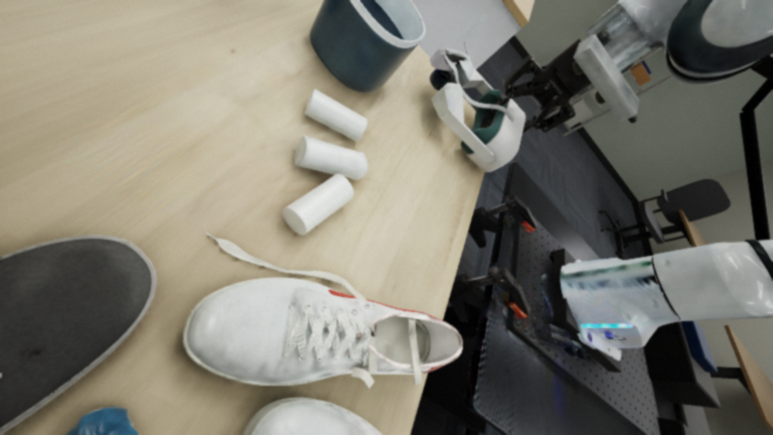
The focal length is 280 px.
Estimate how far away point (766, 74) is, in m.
0.581
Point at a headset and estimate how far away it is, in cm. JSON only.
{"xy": [491, 151], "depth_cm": 51.3}
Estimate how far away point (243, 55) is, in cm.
33.8
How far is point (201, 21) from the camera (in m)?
0.321
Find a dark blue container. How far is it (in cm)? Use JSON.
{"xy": [374, 37], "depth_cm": 35.5}
